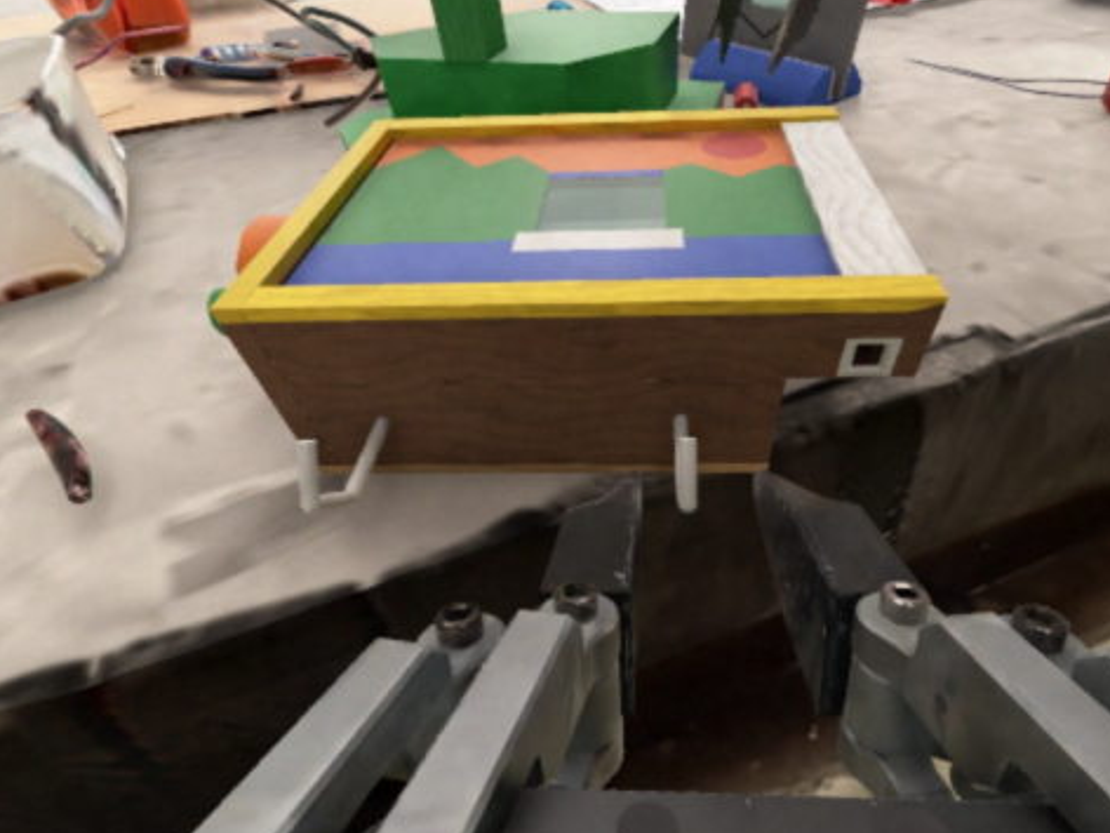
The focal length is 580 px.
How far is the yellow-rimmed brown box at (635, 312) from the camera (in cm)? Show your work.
Actual size ≈ 17.9 cm
Edges: (221, 325), (947, 303)
Size in the image = √((947 - 221)² + (325 - 303)²) = 726 px
Distance from the camera = focal length × actual size / size in the image = 580 × 17.9 / 726 = 14.3 cm
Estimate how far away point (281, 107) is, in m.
0.429
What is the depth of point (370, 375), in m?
0.159
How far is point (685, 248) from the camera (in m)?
0.167
